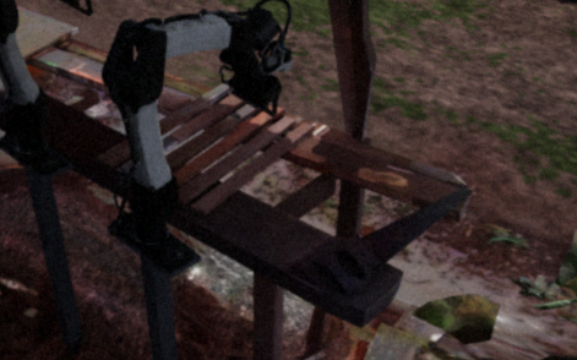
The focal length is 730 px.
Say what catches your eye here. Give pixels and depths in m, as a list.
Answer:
- hand saw (355, 247): 1.589 m
- wooden slat (262, 116): 2.030 m

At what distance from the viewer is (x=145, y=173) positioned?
55.20 inches

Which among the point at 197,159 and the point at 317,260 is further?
the point at 197,159

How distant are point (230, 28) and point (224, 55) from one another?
82mm

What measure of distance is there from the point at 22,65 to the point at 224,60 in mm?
482

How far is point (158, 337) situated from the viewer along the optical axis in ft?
5.43

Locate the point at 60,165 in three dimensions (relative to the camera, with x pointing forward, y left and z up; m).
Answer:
(1.724, 0.533, 0.033)

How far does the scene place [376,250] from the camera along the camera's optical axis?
159.9cm

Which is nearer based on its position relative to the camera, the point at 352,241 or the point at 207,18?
the point at 207,18

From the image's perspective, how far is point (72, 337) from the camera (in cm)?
211.8

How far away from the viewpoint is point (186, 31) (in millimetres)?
1326

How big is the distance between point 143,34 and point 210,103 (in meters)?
0.81

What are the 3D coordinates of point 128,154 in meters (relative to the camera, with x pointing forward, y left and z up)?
(1.855, 0.404, 0.063)

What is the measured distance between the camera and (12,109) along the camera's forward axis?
1.69 meters

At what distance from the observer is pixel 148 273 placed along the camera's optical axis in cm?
155.2

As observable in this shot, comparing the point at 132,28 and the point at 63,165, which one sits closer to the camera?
the point at 132,28

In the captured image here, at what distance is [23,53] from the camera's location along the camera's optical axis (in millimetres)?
2257

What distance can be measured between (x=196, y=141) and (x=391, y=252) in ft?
2.04
